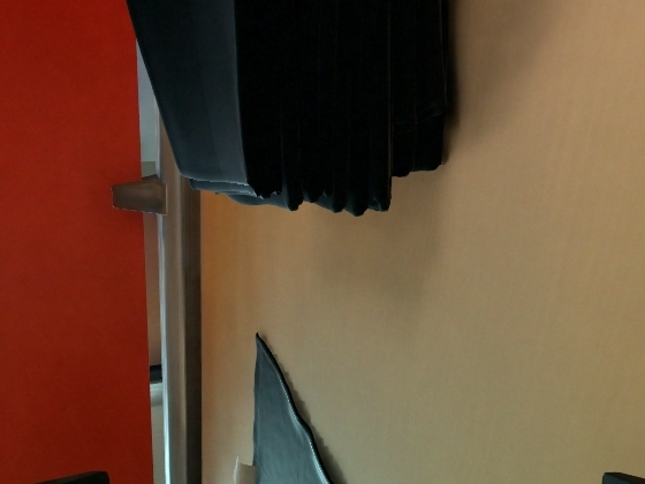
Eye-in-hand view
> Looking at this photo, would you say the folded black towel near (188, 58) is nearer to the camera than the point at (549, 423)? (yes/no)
No.
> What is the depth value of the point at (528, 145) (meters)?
0.253 meters.
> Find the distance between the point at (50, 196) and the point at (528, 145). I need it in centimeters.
87.3 centimeters.
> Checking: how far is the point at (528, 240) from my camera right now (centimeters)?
25.7 centimeters.
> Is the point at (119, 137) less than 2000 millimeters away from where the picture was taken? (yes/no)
Yes.
